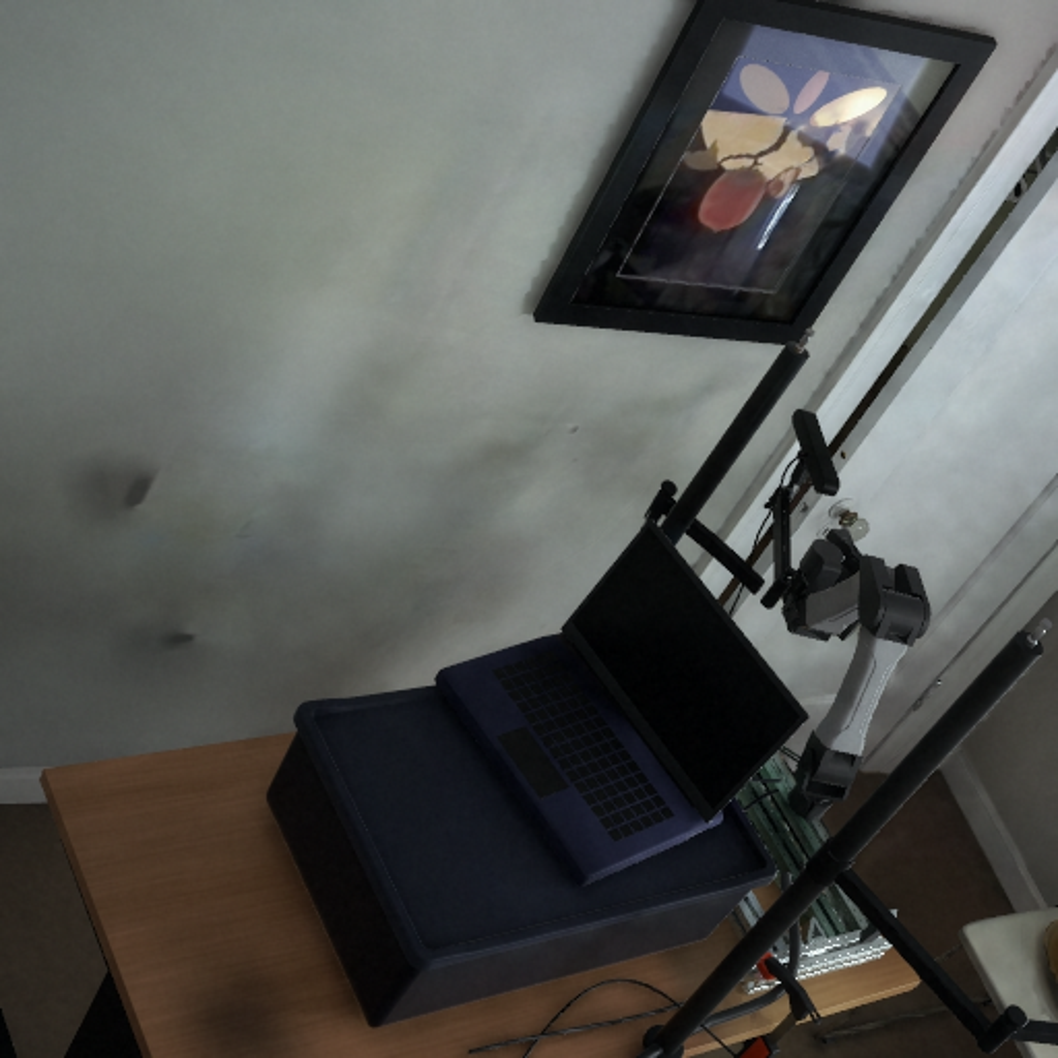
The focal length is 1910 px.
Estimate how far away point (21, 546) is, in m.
2.915
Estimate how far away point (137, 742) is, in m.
3.406
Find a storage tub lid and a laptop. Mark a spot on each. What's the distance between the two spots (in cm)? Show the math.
Storage tub lid: at (432, 829), depth ≈ 244.3 cm
Laptop: at (618, 722), depth ≈ 267.0 cm
Difference in the image plane ≈ 27.4 cm
Depth difference = 267.0 − 244.3 = 22.7 cm
Distance = √(difference in the image plane² + depth difference²) = √(27.4² + 22.7²) = 35.6 cm
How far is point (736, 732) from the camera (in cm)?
255.7
